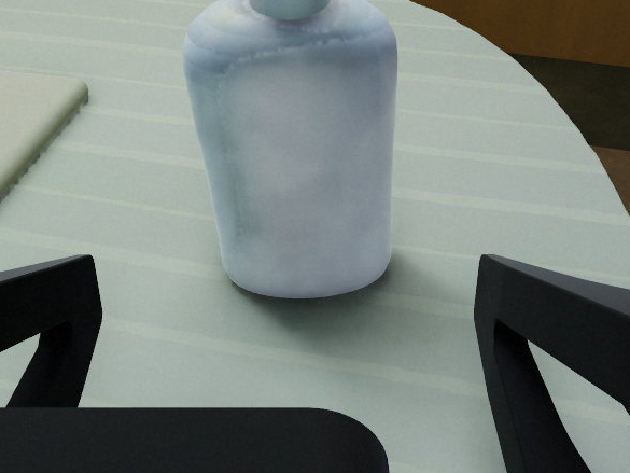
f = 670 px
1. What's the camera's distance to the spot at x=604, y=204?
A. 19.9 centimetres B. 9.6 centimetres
A.
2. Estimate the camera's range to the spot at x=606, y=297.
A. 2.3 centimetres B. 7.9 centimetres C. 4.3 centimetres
B.
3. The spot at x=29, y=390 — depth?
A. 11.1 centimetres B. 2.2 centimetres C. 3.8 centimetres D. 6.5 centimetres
A.
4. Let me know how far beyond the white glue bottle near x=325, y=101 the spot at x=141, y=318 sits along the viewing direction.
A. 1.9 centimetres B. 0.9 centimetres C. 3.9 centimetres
C.
